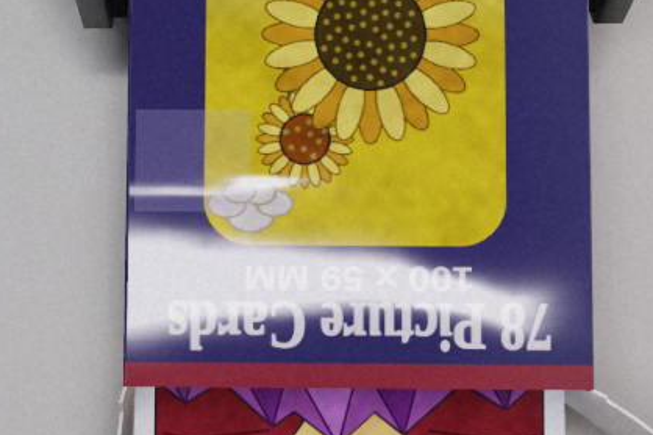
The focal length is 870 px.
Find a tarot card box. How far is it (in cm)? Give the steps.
Location: (374, 133)
Edge pixels: (126, 174), (590, 125)
Size in pixels = √((590 - 126)² + (174 - 125)²) = 467 px
Actual size ≈ 5.9 cm
Distance = focal length · actual size / size in pixels = 870 · 5.9 / 467 = 11.0 cm
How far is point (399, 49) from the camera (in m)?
0.111
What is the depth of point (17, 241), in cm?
13.9
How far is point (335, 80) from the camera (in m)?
0.111
